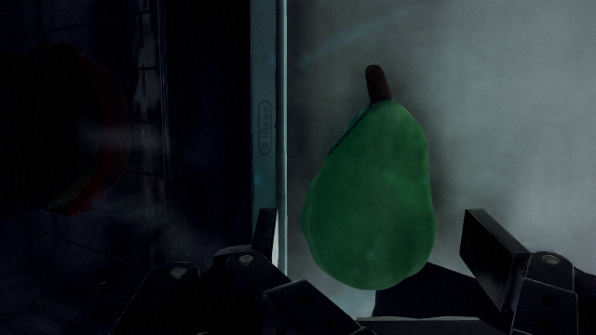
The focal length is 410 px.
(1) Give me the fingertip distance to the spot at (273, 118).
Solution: 6.7 centimeters.
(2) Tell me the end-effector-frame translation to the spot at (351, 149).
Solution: 0.6 centimeters left, 2.9 centimeters up and 0.7 centimeters forward.
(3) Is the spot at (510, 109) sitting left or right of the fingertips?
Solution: Right.
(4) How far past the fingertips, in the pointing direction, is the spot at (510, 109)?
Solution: 1.9 centimeters.
